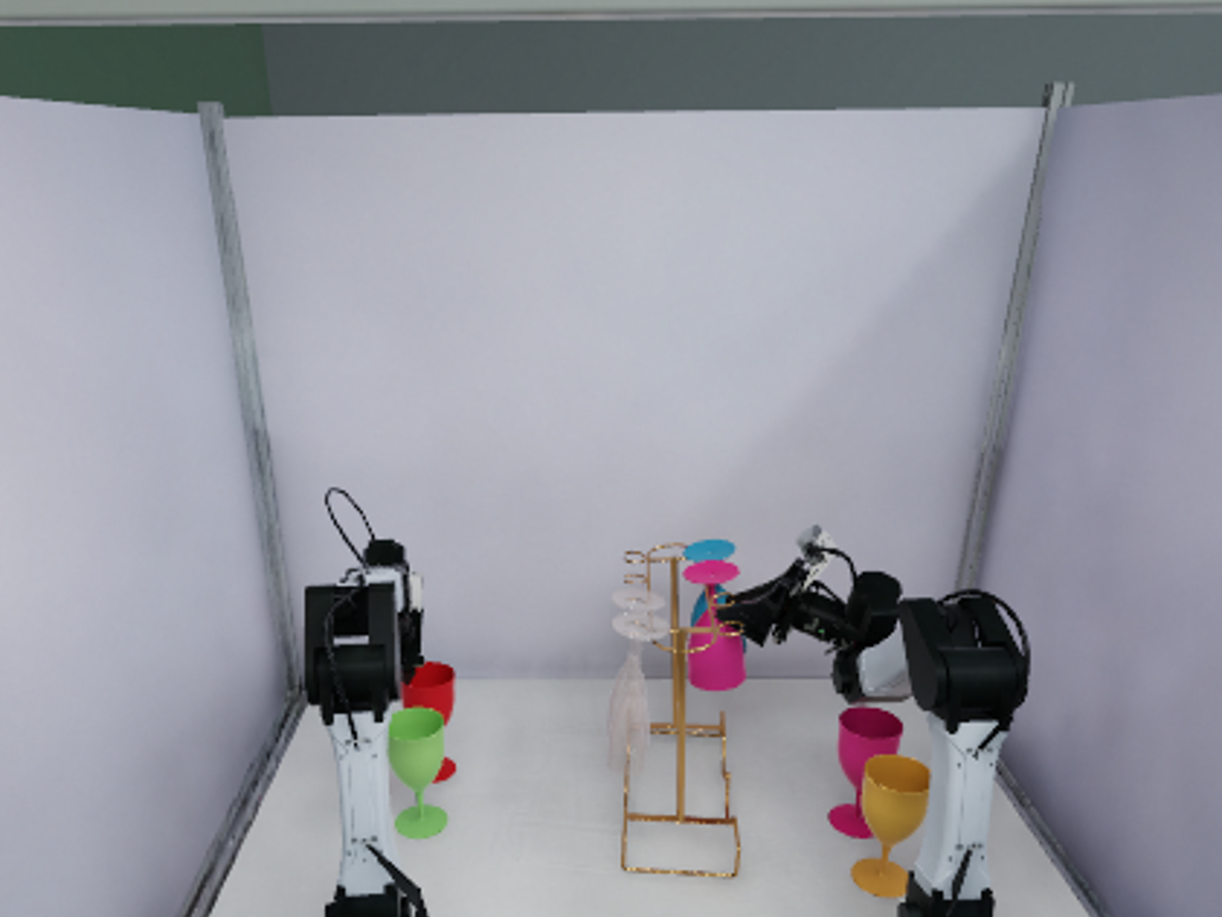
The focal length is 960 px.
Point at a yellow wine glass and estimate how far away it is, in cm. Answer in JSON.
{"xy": [892, 782], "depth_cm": 123.8}
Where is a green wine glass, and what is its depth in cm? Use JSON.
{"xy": [419, 758], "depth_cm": 127.9}
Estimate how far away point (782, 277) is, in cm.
148.5
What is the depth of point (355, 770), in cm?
97.7
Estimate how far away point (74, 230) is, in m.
1.031
